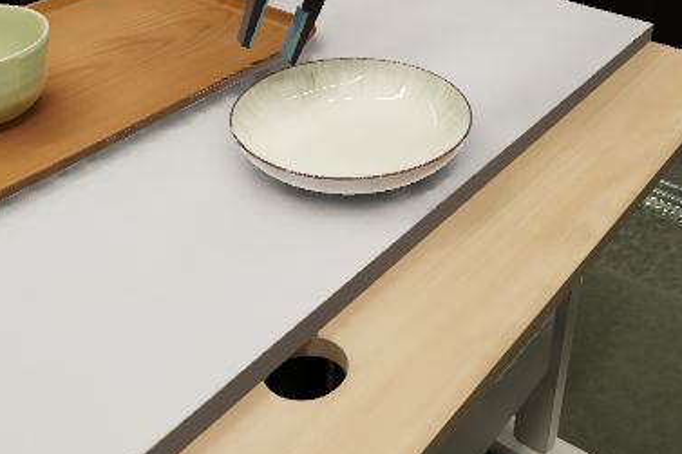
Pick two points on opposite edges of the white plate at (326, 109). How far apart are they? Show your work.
Physical size ~ 18.1 cm
Edges: (230, 125), (472, 125)
Size in pixels = 472 - 230 = 242 px
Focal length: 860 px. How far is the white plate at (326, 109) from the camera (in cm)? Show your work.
Depth = focal length * physical size / size in pixels = 860 * 18.1 / 242 = 64.3 cm
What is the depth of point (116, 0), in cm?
89.0
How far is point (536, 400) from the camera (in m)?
1.126
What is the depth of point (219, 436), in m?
0.457
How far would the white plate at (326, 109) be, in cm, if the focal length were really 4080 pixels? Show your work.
Depth = focal length * physical size / size in pixels = 4080 * 18.1 / 242 = 305.2 cm
